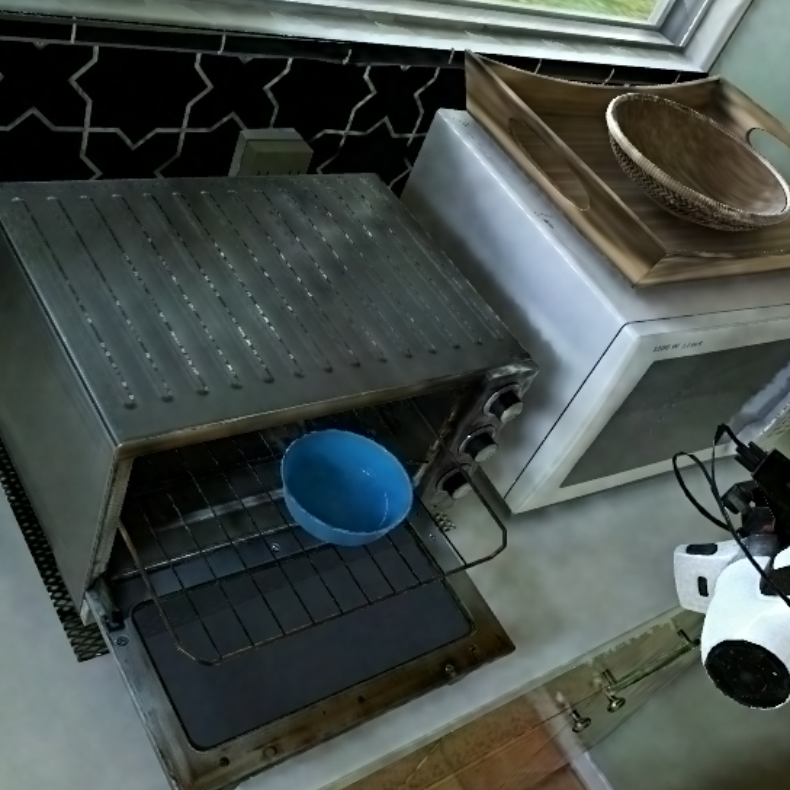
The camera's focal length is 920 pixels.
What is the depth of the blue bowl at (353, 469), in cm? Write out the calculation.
Physical size ~ 11.2 cm
Opposite edges: (296, 439), (388, 531)
Size in pixels = sqrt((388 - 296)**2 + (531 - 439)**2) = 130 px
Distance from the camera = focal length * physical size / size in pixels = 920 * 11.2 / 130 = 79.3 cm
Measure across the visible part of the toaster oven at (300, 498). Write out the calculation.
Physical size ~ 52.3 cm
Opposite edges: (161, 178), (393, 709)
Size in pixels = sqrt((393 - 161)**2 + (709 - 178)**2) = 579 px
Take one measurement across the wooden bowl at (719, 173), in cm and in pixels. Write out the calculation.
Physical size ~ 23.2 cm
Opposite edges: (607, 115), (781, 220)
Size in pixels = sqrt((781 - 607)**2 + (220 - 115)**2) = 203 px
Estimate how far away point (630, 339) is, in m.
0.893
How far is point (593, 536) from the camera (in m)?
1.130
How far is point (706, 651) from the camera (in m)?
0.770
